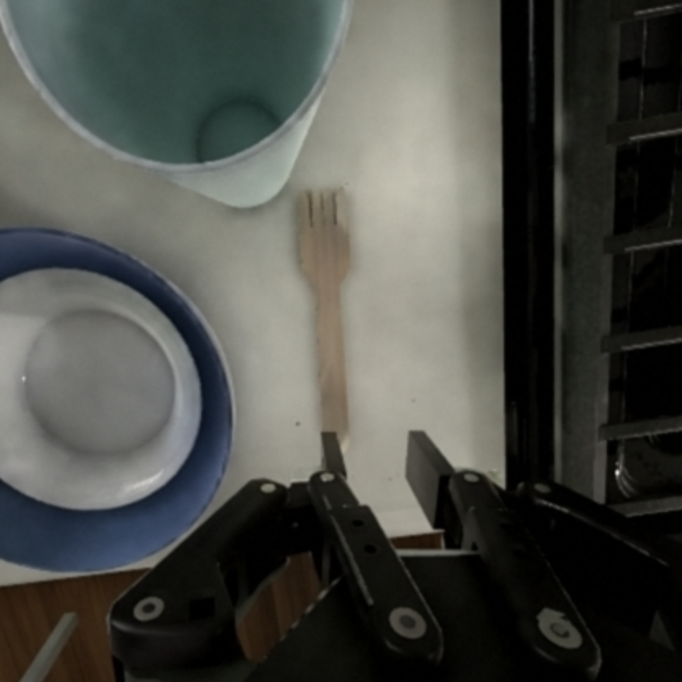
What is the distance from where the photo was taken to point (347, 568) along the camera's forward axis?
0.077 metres

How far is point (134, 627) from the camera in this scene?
0.061 meters

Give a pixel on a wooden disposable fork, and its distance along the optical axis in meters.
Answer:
[334, 251], 0.238 meters

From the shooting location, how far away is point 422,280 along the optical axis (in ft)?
0.816

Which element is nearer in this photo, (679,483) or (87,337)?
(87,337)

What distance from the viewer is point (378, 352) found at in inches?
9.86

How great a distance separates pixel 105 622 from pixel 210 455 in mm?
1530

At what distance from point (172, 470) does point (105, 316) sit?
0.326 feet

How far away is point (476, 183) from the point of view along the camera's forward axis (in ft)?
0.808

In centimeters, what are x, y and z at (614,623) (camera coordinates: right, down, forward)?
(5.2, 5.6, 7.6)

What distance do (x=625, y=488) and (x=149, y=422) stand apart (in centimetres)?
32.8

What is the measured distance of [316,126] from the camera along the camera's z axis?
232 mm

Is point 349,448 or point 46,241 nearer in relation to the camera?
point 46,241

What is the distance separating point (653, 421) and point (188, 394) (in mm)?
261

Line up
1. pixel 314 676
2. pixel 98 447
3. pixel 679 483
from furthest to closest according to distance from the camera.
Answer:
1. pixel 679 483
2. pixel 98 447
3. pixel 314 676

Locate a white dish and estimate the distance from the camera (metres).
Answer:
[25, 355], 0.215 metres

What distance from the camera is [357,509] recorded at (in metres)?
0.095

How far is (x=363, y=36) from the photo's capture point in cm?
23.1

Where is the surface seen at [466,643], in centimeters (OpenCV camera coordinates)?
(2.2, 5.5, 6.7)
